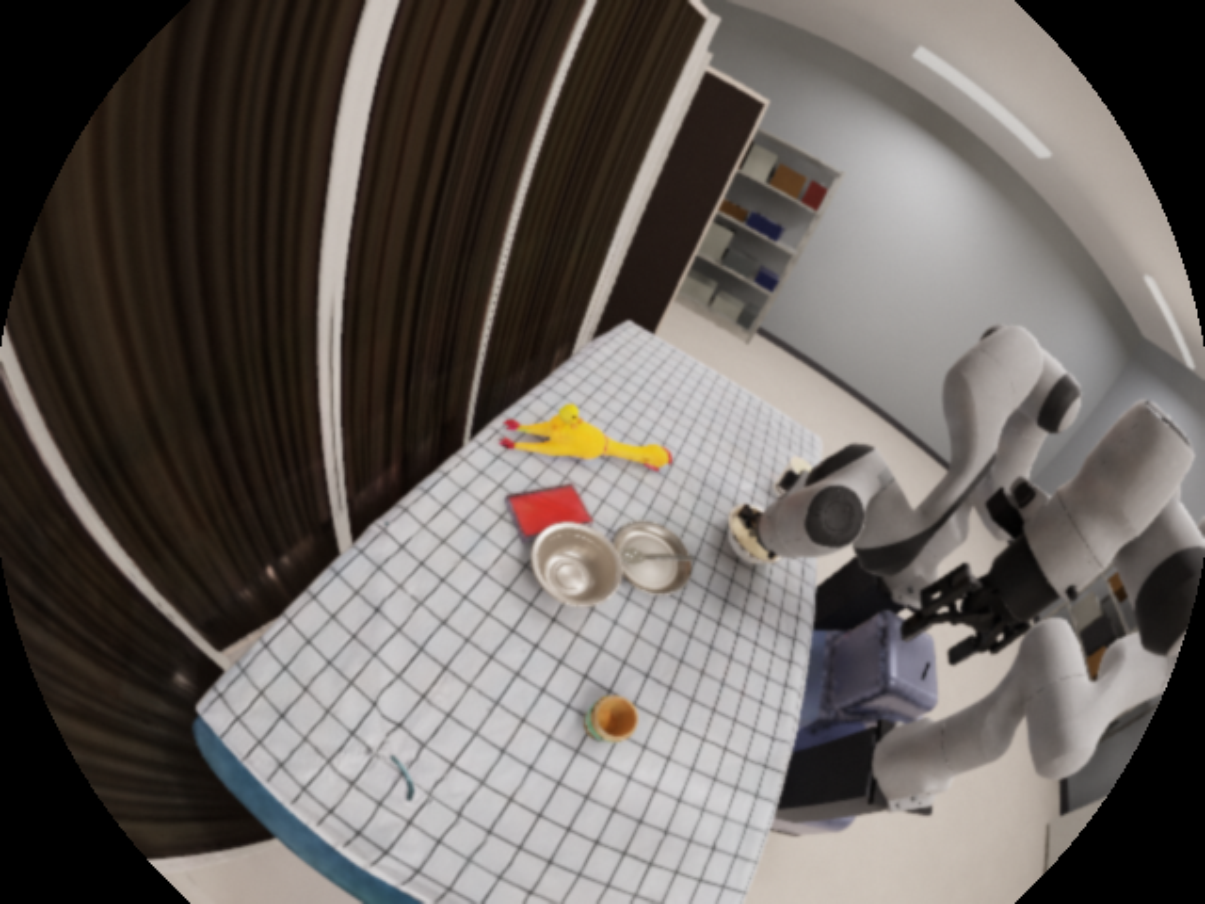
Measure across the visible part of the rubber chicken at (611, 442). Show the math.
True size ≈ 31.7 cm
Edges: (506, 428), (669, 451)
Apparent size = sqrt((669 - 506)^2 + (451 - 428)^2) = 165 px
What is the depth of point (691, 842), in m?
0.358
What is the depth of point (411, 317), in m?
0.709
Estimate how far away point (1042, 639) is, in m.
0.320
